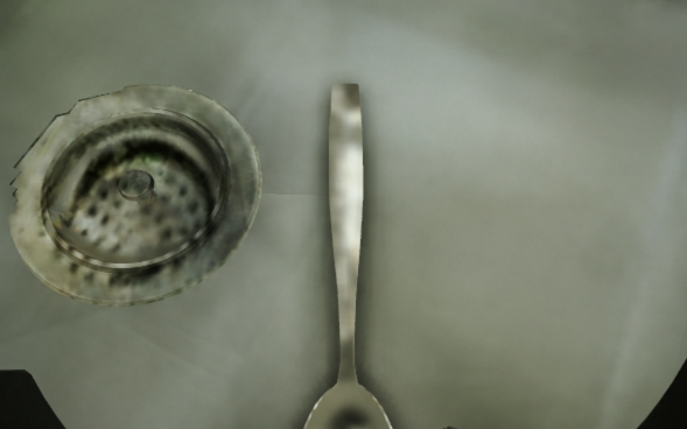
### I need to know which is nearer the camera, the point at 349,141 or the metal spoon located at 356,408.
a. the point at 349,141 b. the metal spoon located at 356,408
b

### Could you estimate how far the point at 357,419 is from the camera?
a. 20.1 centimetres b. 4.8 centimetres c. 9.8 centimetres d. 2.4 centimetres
a

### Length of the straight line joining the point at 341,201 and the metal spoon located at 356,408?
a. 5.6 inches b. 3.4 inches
b

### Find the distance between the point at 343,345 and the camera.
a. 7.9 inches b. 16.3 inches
a

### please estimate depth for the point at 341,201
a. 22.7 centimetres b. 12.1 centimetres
a

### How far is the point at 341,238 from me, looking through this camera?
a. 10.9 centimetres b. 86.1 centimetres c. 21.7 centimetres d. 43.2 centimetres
c

